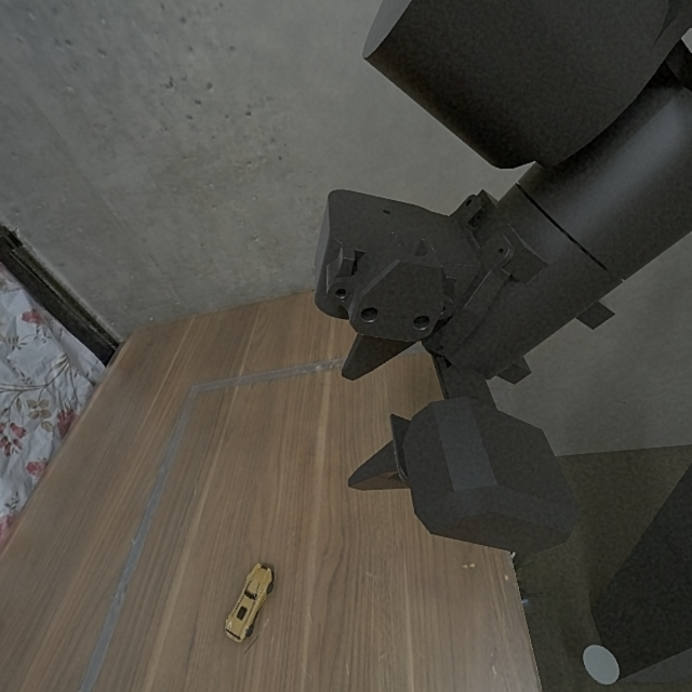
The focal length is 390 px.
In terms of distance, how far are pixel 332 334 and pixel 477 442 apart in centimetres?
59.6

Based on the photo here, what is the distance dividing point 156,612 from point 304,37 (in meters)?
0.76

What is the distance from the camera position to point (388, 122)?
601mm

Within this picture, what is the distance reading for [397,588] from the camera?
0.41 metres

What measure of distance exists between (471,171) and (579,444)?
0.99 metres

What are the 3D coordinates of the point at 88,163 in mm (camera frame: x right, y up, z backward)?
(-443, 313, -672)

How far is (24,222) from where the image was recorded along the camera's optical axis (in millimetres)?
761

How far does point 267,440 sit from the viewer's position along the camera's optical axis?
0.59 m

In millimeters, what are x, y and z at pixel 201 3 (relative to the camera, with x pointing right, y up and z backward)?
(-189, 448, -511)

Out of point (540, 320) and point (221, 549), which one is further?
point (221, 549)

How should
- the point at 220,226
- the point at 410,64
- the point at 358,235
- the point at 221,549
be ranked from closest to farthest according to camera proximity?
the point at 410,64 → the point at 358,235 → the point at 221,549 → the point at 220,226

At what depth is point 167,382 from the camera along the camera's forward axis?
0.76m

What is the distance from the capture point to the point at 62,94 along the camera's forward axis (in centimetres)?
59.7

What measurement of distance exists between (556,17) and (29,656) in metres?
0.74

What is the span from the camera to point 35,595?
1.742 ft

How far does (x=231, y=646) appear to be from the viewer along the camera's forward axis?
1.380ft

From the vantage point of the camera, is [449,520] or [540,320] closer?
[449,520]
